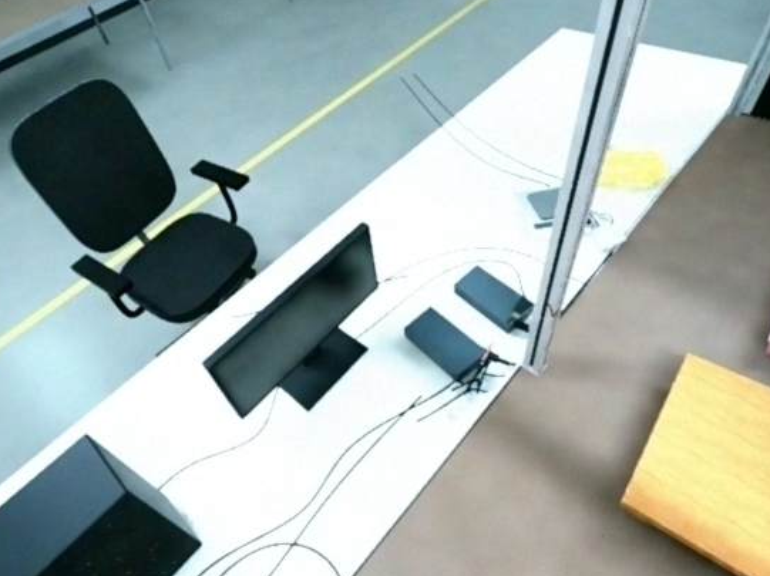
Q: Report the depth value at the weighing scale near (527, 209). A rough figure will do.
A: 145 centimetres
Q: To grasp the power supply near (486, 299), what opening width is needed? A rough figure will do.
A: 10 centimetres
Q: Camera-wise, the screen near (305, 322) or the yellow box near (661, 174), which is closer?
A: the screen
Q: how long is the power supply near (486, 299)
A rough figure will do.
A: 19 centimetres
Q: Between the weighing scale near (527, 209) and the power supply near (486, 299), what's the distance? A rough figure will do.
A: 36 centimetres
